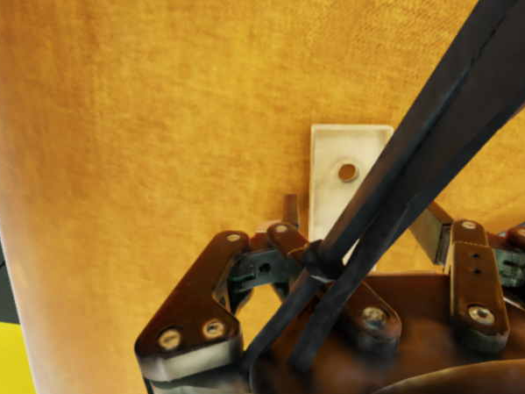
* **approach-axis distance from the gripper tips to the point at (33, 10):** 0.014 m
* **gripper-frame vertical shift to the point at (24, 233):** down 0.031 m
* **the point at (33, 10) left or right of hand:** left
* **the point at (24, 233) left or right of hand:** left
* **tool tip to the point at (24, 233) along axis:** 0.025 m
